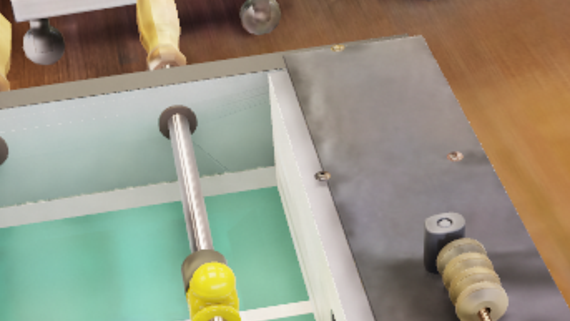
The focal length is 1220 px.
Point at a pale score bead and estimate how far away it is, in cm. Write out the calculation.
Pixel: (487, 295)
Opposite edges: (455, 311), (506, 296)
Size in pixels = √((506 - 455)² + (311 - 296)²) = 53 px
Real size ≈ 3.0 cm
Distance = focal length × real size / size in pixels = 1220 × 3.0 / 53 = 69.1 cm
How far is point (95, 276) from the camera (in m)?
0.95
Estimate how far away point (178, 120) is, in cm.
95.6
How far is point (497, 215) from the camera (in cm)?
79.5
